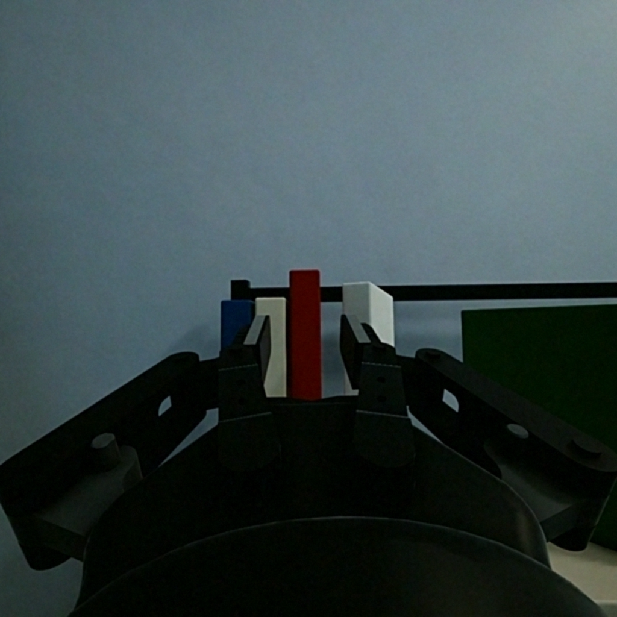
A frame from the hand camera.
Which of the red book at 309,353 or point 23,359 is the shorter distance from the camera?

the red book at 309,353

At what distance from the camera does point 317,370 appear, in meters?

roughly 0.223 meters

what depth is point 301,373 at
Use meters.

roughly 0.223 meters

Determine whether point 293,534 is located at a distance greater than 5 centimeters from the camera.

no

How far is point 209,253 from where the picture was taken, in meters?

roughly 0.444 meters

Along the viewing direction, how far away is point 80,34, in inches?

roughly 18.5 inches

